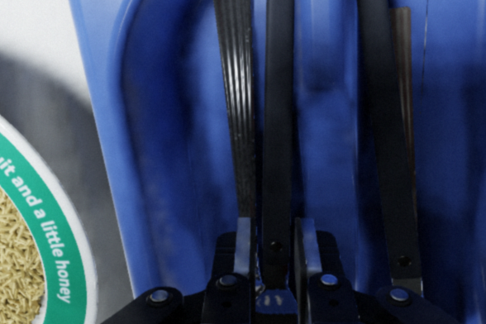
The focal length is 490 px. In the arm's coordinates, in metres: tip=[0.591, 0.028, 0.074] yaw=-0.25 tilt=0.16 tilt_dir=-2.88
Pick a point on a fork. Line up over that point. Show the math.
Fork: pixel (276, 112)
Where the gripper would land: (280, 217)
Gap right in the image: about -0.003 m
Gap up in the image: about 0.044 m
Image right, in the arm's axes = (cos(yaw), sin(yaw)) = (cos(-0.25), sin(-0.25)) = (0.969, -0.247)
Image up, in the arm's axes = (-sin(yaw), cos(yaw)) = (0.247, 0.969)
Move = gap right * image right + gap up * image up = -0.003 * (0.969, -0.247) + 0.044 * (0.247, 0.969) = (0.008, 0.043) m
Goal = tip + move = (0.591, 0.028) + (0.008, 0.043) = (0.599, 0.071) m
Length of the move = sqrt(0.008^2 + 0.043^2) = 0.044 m
Lined up before the move (within 0.02 m)? 0.044 >= 0.02, so no
